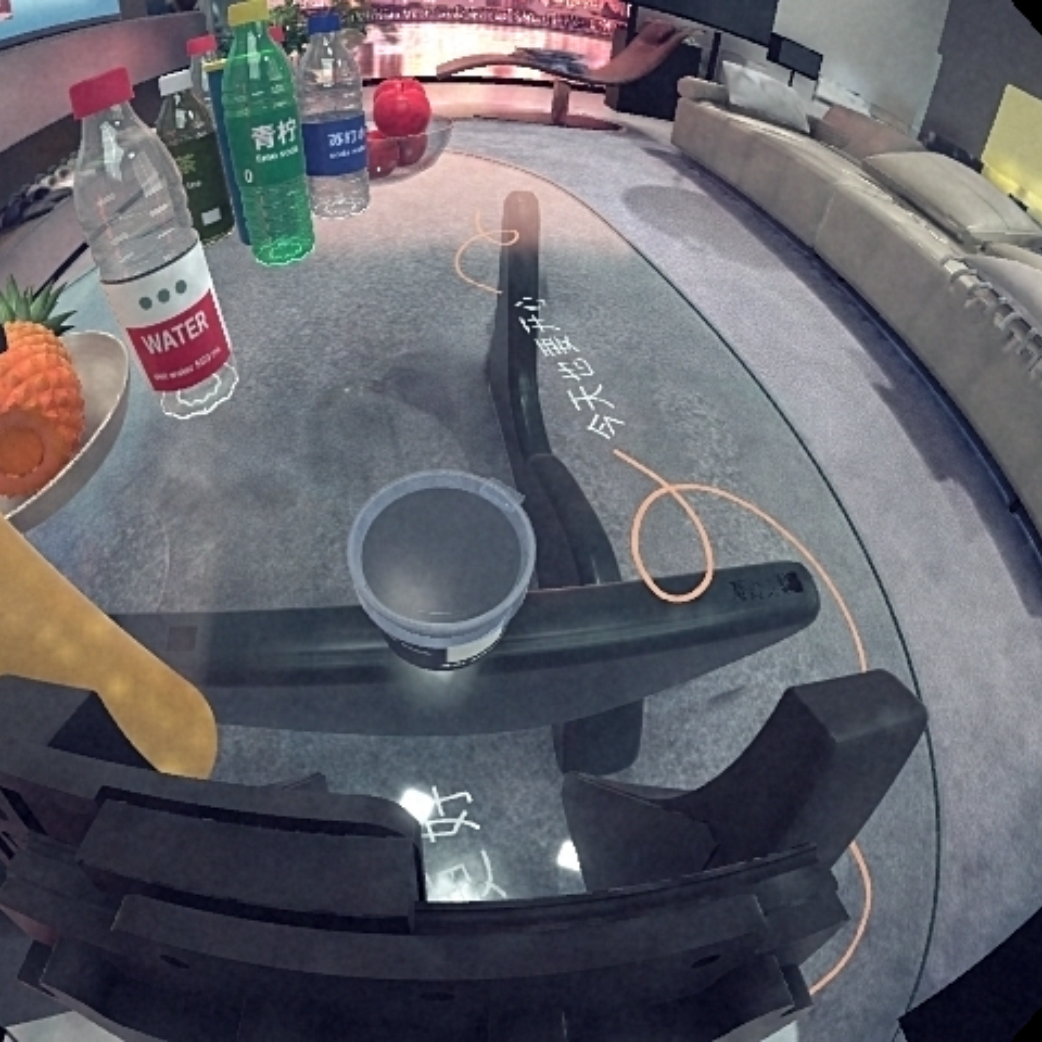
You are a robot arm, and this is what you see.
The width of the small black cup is 6.7cm.
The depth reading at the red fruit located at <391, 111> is 44.9cm.
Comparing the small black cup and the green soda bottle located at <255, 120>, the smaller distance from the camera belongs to the small black cup.
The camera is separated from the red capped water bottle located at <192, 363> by 27.4cm.
